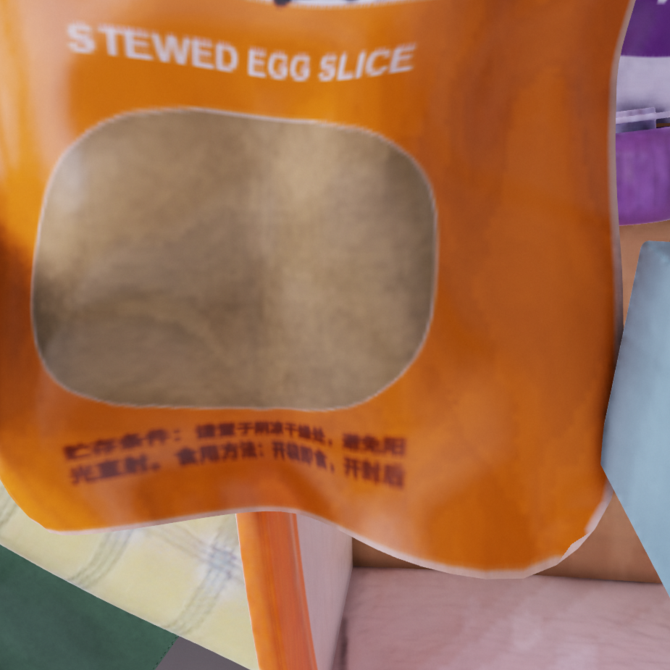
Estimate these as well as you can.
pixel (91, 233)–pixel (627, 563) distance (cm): 20.1
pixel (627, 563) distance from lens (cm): 23.3
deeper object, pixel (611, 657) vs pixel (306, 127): pixel (611, 657)
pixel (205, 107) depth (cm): 6.8
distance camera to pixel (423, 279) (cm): 7.4
